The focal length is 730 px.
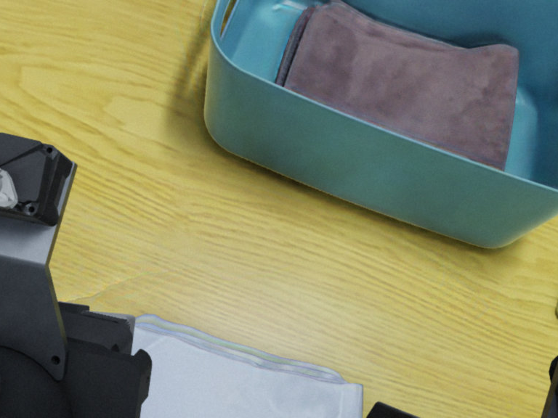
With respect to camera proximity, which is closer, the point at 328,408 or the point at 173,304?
the point at 328,408

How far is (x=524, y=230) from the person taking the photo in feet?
1.822

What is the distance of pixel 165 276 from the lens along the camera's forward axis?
20.94 inches

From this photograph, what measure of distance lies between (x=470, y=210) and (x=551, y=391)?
0.889ft

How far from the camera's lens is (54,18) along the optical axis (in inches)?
23.91

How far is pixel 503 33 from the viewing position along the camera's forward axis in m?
0.640

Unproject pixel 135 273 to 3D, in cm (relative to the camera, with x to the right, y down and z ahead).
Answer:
(-10.3, 4.7, 52.8)

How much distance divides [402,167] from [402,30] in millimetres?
182

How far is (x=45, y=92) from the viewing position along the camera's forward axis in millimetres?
575

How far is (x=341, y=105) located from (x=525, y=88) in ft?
0.651

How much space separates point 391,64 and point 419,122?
2.45 inches

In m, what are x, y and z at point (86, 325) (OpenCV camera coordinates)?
(-0.075, 0.046, 0.289)

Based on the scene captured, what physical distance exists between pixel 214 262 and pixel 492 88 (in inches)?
10.89

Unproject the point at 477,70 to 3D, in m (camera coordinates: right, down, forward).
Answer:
(0.169, -0.118, 0.622)

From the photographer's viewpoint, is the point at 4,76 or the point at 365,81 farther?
the point at 365,81

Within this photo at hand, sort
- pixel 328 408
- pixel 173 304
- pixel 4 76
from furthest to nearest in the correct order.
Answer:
pixel 4 76 > pixel 173 304 > pixel 328 408

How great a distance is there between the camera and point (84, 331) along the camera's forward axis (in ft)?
0.927

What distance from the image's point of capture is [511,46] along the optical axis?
0.648 metres

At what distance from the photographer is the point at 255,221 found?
56.7 centimetres

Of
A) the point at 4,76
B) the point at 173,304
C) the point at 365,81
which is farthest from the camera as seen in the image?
the point at 365,81

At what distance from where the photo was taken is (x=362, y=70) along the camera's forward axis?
616 millimetres

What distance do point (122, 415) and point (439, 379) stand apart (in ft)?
1.089
